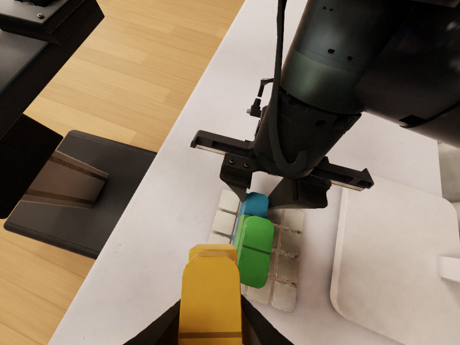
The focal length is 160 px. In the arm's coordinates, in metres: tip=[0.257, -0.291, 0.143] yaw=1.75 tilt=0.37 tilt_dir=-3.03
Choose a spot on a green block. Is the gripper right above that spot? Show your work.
Green block: pixel (248, 239)
Spot straight below the gripper: (215, 255)
Error right in the picture ≈ 0.033 m
Error up in the picture ≈ 0.029 m
Picture right, in the arm's axes = (cos(yaw), sin(yaw)) = (cos(1.75), sin(1.75)) = (-0.178, 0.984)
Picture up, in the arm's axes = (-sin(yaw), cos(yaw)) = (-0.984, -0.178)
Move = error right × picture right + error up × picture up = 0.033 × (-0.178, 0.984) + 0.029 × (-0.984, -0.178) = (-0.034, 0.027) m
Target = tip + move = (0.257, -0.291) + (-0.034, 0.027) = (0.223, -0.264) m
Length of the move = √((-0.034)² + 0.027²) = 0.043 m
Lined up (within 0.02 m)? 0.043 ≥ 0.02, so no
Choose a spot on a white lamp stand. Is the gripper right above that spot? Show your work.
White lamp stand: pixel (406, 258)
Spot straight below the gripper: (215, 255)
Error right in the picture ≈ 0.266 m
Error up in the picture ≈ -0.003 m
Picture right, in the arm's axes = (cos(yaw), sin(yaw)) = (cos(1.75), sin(1.75)) = (-0.178, 0.984)
Picture up, in the arm's axes = (-sin(yaw), cos(yaw)) = (-0.984, -0.178)
Move = error right × picture right + error up × picture up = 0.266 × (-0.178, 0.984) + (-0.003) × (-0.984, -0.178) = (-0.044, 0.262) m
Target = tip + move = (0.257, -0.291) + (-0.044, 0.262) = (0.213, -0.029) m
Length of the move = √((-0.044)² + 0.262²) = 0.266 m
Lined up (within 0.02 m)? 0.266 ≥ 0.02, so no
